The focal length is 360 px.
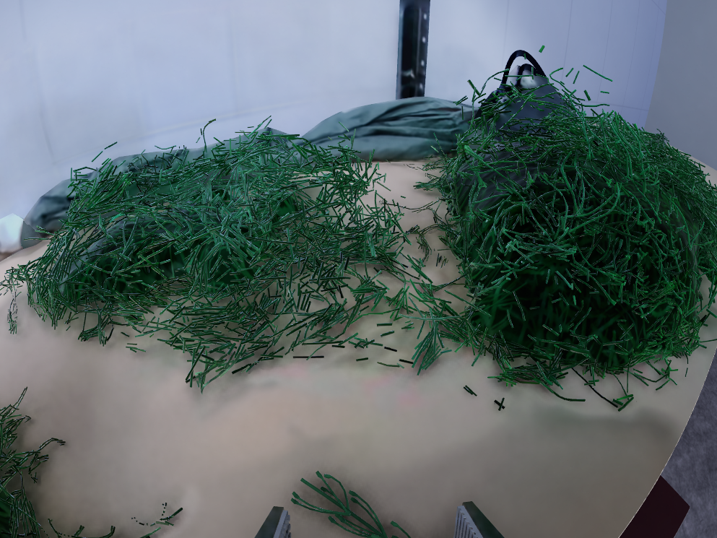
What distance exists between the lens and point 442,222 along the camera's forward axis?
435mm

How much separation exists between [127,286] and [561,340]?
1.328ft

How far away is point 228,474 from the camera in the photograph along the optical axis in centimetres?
18.9

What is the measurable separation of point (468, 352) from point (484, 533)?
17.5 cm

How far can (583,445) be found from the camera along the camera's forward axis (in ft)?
0.658

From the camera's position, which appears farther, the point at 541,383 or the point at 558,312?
the point at 558,312

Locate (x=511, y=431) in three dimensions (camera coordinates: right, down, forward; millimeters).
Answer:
(107, 113, 216)

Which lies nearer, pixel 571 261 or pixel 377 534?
pixel 377 534

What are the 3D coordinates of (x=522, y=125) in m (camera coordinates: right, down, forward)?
(0.310, -0.270, 0.591)

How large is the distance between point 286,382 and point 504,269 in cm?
21.0

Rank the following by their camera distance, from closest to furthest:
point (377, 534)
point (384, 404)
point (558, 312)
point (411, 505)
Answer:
1. point (377, 534)
2. point (411, 505)
3. point (384, 404)
4. point (558, 312)

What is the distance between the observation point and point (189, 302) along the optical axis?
31.1 cm

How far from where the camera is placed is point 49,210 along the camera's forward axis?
395mm

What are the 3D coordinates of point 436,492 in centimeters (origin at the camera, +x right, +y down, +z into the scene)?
(4.8, 13.5, 18.5)

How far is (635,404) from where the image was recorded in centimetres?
22.1

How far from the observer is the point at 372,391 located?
9.67 inches

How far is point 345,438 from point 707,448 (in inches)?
63.48

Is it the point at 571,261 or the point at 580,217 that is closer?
the point at 580,217

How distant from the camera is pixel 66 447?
0.179m

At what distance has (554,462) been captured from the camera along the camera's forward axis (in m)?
0.194

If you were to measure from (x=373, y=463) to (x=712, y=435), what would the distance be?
166.2 cm

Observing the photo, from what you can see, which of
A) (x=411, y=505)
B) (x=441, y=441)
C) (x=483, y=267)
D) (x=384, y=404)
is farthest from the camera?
(x=483, y=267)

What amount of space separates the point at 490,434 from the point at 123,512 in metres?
0.250
